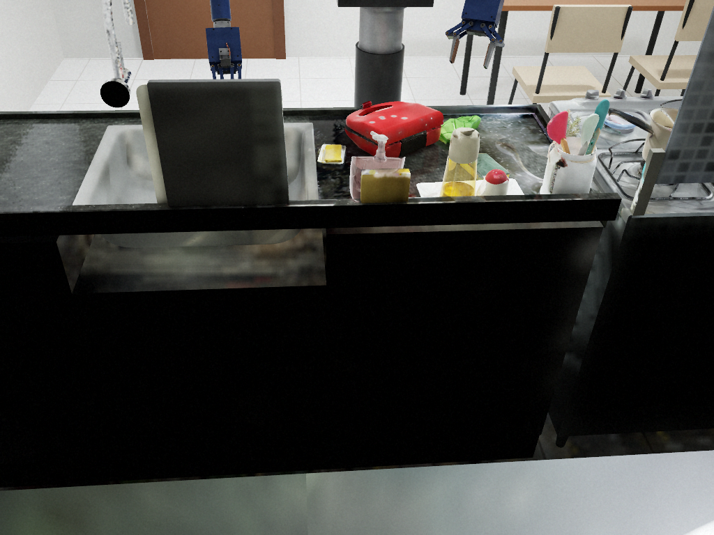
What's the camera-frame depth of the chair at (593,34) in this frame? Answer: 2.99 meters
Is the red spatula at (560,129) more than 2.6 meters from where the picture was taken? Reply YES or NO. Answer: NO
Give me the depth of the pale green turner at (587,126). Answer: 1.49 meters
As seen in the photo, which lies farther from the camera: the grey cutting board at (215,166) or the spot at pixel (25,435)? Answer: the spot at pixel (25,435)
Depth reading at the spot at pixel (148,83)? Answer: 1.29 meters
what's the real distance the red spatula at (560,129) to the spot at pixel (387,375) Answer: 0.77 meters
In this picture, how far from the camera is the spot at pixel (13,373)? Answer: 1.72 meters
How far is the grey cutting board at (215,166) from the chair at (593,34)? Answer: 2.21 meters
